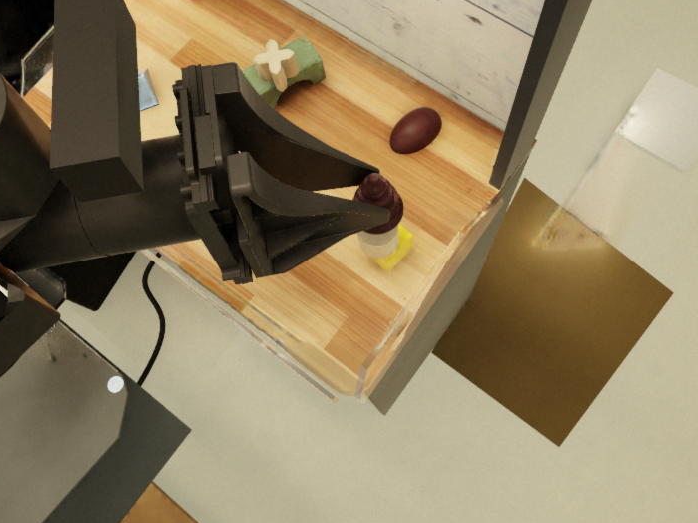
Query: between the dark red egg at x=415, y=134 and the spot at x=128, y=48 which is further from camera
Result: the dark red egg at x=415, y=134
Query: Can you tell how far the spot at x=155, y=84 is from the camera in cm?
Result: roughly 54 cm
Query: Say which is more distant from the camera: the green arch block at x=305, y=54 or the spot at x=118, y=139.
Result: the green arch block at x=305, y=54
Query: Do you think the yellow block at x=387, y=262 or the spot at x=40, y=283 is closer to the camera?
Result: the yellow block at x=387, y=262
